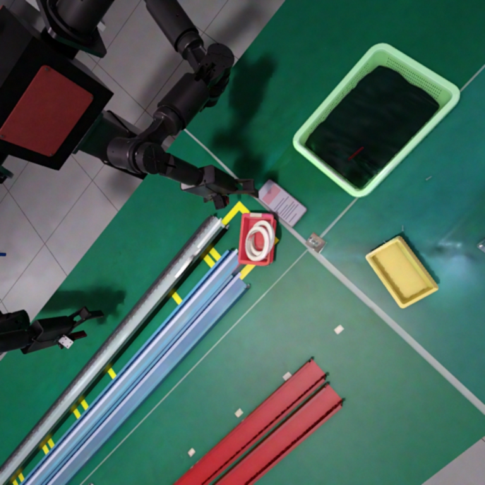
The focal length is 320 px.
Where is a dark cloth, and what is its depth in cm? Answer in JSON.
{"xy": [365, 128], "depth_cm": 83.7}
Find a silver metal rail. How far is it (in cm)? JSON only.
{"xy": [159, 295], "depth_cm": 109.3}
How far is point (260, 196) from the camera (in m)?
0.987
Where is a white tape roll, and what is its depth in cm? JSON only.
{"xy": [264, 233], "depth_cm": 91.1}
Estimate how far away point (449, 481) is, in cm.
137.7
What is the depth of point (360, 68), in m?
0.837
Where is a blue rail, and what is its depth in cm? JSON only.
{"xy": [207, 320], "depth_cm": 102.4}
